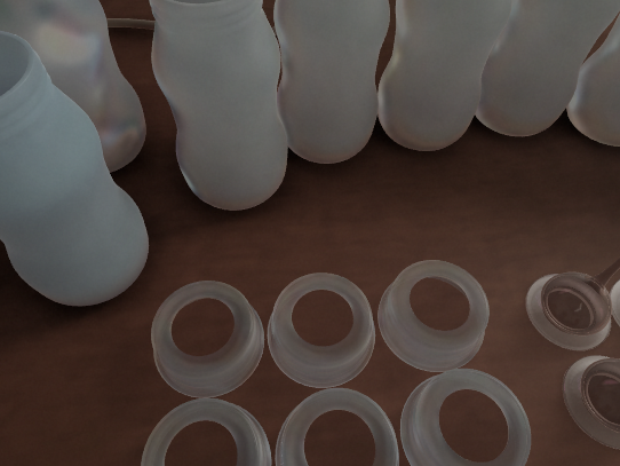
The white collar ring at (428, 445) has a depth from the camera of 0.164 m.
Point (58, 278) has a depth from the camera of 0.184 m.
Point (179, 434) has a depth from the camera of 0.182 m.
